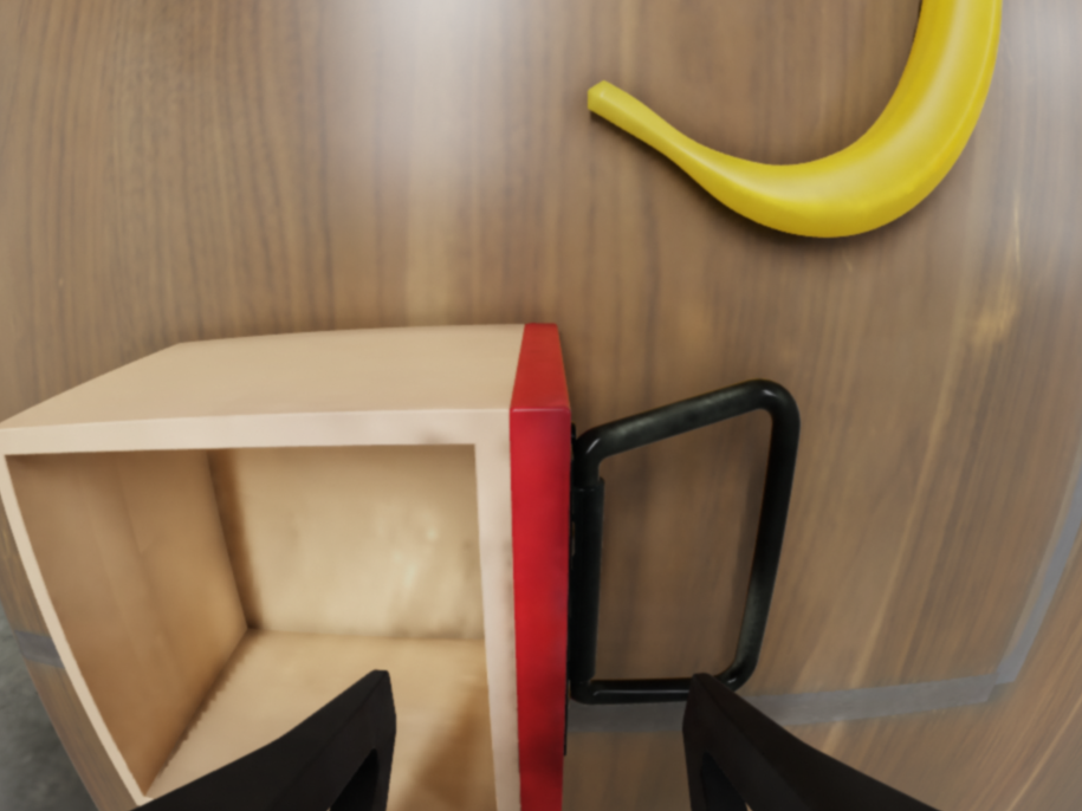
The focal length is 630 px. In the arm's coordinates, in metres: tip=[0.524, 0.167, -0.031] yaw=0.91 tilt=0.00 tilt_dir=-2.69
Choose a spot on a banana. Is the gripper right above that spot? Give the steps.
Banana: at (931, 85)
Spot straight below the gripper: (540, 682)
Gap right in the image ≈ 0.106 m
Gap up in the image ≈ 0.133 m
Image right, in the arm's axes = (cos(yaw), sin(yaw)) = (cos(0.91), sin(0.91)) = (0.614, 0.790)
Image up, in the arm's axes = (-sin(yaw), cos(yaw)) = (-0.790, 0.614)
Move = gap right × image right + gap up × image up = 0.106 × (0.614, 0.790) + 0.133 × (-0.790, 0.614) = (-0.040, 0.165) m
New position = tip + move = (0.524, 0.167) + (-0.040, 0.165) = (0.484, 0.332) m
Length of the move = √((-0.040)² + 0.165²) = 0.170 m
Lined up (within 0.02 m)? 0.170 ≥ 0.02, so no
